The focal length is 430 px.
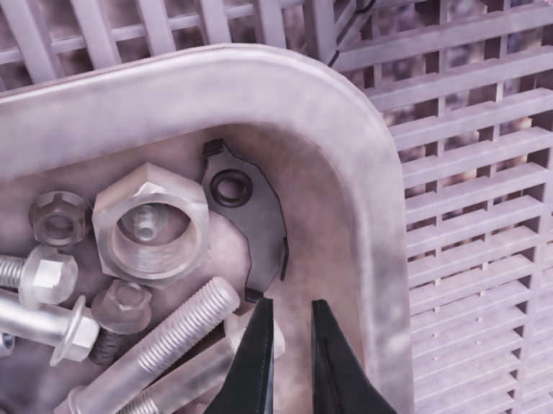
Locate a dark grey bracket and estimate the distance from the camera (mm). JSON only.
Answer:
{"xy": [252, 214], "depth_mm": 111}

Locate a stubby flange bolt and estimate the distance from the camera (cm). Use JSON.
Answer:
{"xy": [49, 270], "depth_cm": 9.5}

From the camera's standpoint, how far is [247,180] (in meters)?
0.105

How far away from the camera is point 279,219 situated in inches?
4.44

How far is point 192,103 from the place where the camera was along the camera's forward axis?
2.71 inches

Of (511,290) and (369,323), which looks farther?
(511,290)

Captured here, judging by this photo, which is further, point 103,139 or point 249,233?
point 249,233

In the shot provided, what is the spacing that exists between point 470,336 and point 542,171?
6.9cm

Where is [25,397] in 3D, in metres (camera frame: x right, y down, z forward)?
(-0.071, 0.054, 0.122)

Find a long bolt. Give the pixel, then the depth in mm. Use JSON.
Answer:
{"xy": [200, 308], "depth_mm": 114}

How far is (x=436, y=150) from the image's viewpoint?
13.4 cm

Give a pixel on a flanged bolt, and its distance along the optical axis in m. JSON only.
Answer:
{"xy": [111, 305], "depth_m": 0.103}

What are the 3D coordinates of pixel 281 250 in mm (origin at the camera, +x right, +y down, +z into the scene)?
(1, 12, 116)

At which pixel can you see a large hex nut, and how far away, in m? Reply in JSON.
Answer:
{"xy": [194, 253], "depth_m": 0.101}

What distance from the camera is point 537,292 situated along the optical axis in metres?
0.169

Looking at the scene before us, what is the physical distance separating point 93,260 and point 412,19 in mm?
113

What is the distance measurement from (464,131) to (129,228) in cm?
9.8

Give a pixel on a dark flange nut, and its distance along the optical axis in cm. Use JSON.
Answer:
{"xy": [57, 206], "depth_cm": 9.4}

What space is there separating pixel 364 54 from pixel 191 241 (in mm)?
64

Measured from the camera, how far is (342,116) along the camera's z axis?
0.077 meters

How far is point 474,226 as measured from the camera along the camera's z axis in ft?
0.477

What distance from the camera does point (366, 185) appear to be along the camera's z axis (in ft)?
0.277

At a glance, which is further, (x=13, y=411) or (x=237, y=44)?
(x=13, y=411)
